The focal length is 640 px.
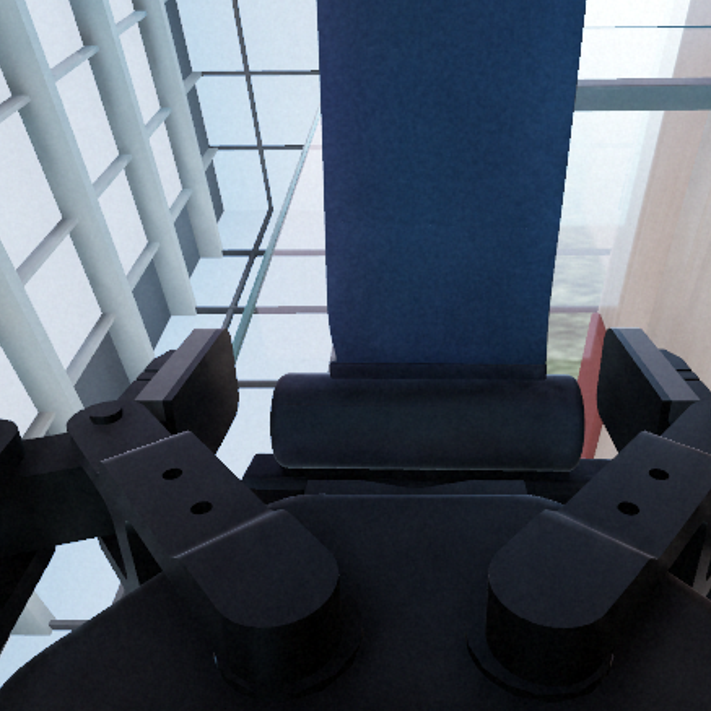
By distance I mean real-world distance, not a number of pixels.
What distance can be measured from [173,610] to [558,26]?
111 millimetres

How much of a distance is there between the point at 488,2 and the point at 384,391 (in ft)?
0.25

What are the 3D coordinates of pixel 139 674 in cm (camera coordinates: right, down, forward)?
(-2.1, 3.1, 6.3)

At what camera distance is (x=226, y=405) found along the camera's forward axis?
0.15 metres

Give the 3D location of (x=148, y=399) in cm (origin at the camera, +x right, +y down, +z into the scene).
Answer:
(-3.6, 0.8, 11.5)

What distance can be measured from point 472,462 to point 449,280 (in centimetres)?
4.0

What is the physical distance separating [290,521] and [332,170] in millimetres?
78

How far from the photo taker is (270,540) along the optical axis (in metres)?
0.07

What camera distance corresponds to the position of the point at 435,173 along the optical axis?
125 millimetres

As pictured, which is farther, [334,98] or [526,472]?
[526,472]

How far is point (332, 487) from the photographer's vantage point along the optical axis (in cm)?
9.0

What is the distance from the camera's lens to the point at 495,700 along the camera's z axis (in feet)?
0.19

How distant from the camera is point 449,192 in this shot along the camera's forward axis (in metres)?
0.13

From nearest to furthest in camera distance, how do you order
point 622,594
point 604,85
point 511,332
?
point 622,594, point 511,332, point 604,85

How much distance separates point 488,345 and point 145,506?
83 mm

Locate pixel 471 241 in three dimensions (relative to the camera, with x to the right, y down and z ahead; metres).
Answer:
(0.024, -0.023, 0.130)

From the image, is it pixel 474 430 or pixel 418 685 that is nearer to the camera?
pixel 418 685

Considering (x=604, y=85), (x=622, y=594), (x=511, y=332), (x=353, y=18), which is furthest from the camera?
(x=604, y=85)

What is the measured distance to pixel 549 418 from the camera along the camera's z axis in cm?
13.3

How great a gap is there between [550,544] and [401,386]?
7.8 cm

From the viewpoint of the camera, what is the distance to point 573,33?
11.3cm

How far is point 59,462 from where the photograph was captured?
0.11 meters
